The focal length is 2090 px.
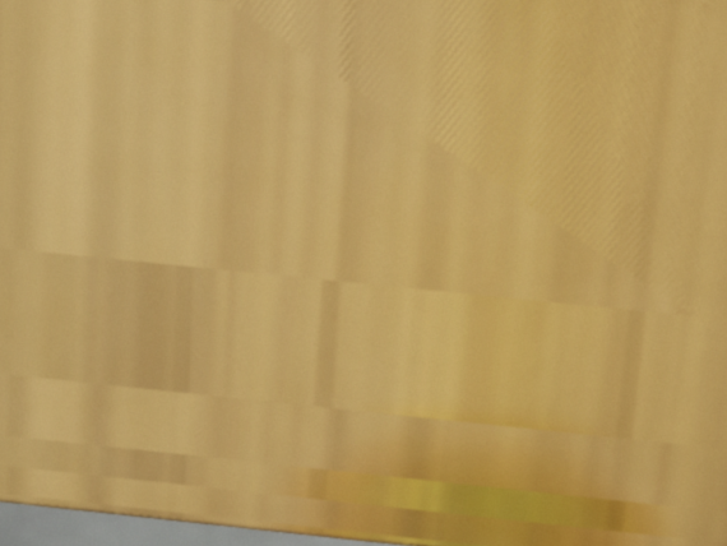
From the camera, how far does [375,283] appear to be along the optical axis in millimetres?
441

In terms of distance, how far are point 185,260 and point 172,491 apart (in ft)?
0.175

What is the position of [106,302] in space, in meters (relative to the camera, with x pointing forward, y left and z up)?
(0.449, 0.055, -0.006)

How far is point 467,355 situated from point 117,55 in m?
0.097

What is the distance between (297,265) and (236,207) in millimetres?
18

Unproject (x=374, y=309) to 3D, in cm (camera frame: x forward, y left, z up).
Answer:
(44.3, -0.2, -0.8)

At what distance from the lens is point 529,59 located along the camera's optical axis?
16.67 inches

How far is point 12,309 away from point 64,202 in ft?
0.090

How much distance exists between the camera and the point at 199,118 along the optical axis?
43.5cm

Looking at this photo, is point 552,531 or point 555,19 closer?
point 555,19

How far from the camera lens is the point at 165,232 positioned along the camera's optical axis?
0.443 m

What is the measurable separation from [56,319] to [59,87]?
0.051 meters

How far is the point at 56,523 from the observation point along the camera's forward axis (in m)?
0.854

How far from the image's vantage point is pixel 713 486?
446mm

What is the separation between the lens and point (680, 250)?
432 millimetres

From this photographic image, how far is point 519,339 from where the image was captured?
442mm

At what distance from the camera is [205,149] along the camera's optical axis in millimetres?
437

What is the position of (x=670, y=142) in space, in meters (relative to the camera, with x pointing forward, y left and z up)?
(0.425, -0.063, 0.027)

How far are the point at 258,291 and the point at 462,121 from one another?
57mm
